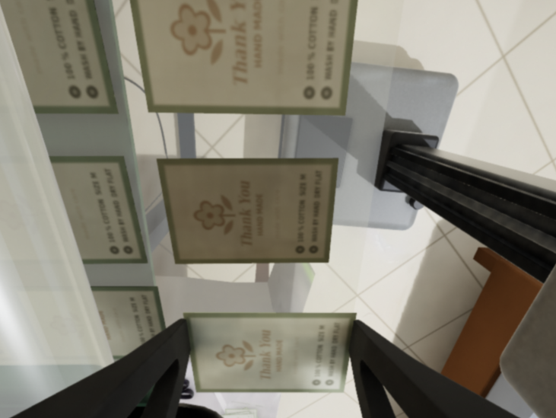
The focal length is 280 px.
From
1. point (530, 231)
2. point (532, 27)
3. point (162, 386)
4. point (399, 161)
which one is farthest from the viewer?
point (532, 27)

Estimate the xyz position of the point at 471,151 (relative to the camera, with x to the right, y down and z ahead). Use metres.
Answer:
(0.701, -0.196, 1.079)

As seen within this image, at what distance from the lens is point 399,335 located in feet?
4.458

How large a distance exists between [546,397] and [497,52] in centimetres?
112.8

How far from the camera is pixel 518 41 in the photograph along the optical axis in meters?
0.975

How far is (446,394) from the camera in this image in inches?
2.22

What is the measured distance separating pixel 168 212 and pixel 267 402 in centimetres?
57.3

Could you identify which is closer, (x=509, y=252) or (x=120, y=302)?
(x=120, y=302)

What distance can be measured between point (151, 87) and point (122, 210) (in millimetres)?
47

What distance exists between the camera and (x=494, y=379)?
102.4 centimetres

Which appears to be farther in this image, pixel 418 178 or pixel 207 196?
pixel 418 178

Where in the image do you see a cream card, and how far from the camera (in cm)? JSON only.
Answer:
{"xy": [233, 216], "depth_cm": 10.8}

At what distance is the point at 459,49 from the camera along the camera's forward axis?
97.7 centimetres

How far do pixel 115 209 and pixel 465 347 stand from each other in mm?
1493

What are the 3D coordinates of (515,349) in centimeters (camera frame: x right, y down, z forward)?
(18.8, 11.4, 21.6)

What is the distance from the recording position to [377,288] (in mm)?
1262

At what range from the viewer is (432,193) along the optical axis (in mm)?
582

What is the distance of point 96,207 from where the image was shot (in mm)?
109
